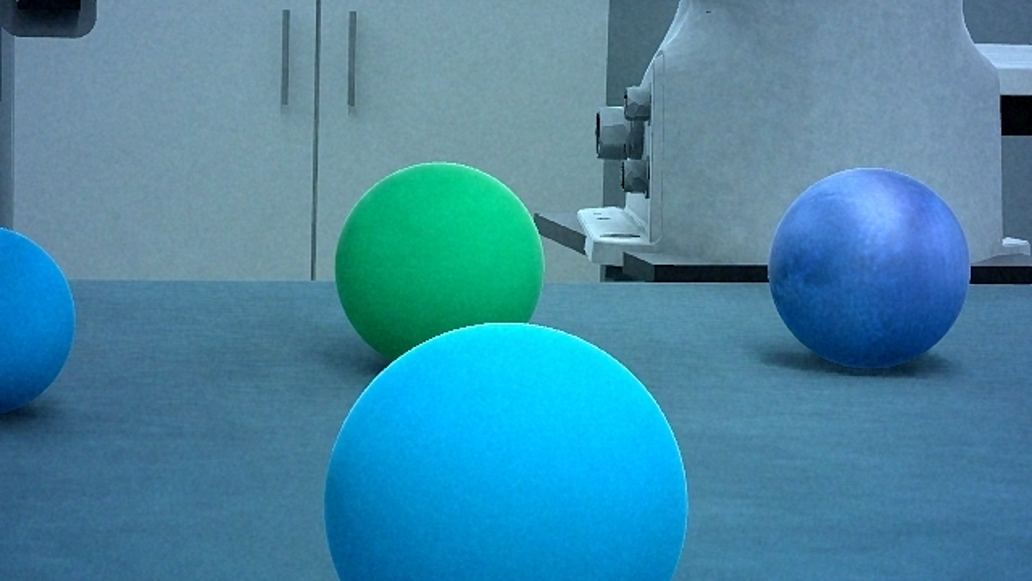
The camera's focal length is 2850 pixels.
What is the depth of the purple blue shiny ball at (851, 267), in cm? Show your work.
True size ~ 6.2 cm
Edge pixels: (767, 267), (970, 267)
Apparent size = 970 - 767 = 203 px
Distance = focal length * true size / apparent size = 2850 * 6.2 / 203 = 87.0 cm
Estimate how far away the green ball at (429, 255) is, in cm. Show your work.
True size ~ 6.2 cm
Edge pixels: (335, 282), (535, 226)
Apparent size = sqrt((535 - 335)**2 + (282 - 226)**2) = 208 px
Distance = focal length * true size / apparent size = 2850 * 6.2 / 208 = 85.0 cm
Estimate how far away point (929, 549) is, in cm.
61.7
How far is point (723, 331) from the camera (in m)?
0.96
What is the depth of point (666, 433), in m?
0.49
